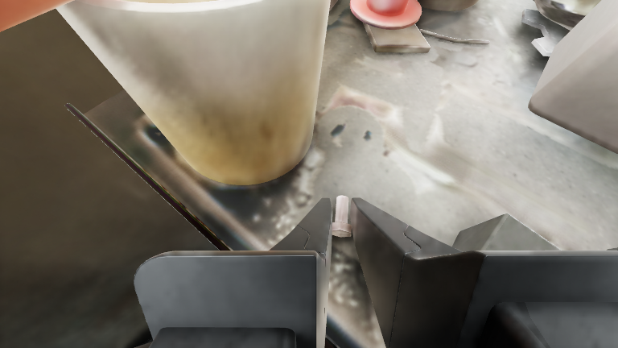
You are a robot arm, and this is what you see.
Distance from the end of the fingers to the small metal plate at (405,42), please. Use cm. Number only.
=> 13.8
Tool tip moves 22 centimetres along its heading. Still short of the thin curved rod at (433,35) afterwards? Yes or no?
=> No
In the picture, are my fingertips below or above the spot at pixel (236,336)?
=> Above
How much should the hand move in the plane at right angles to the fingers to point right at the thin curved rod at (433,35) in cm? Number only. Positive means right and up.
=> (+8.0, +8.9)
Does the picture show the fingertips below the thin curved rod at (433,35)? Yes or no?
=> Yes
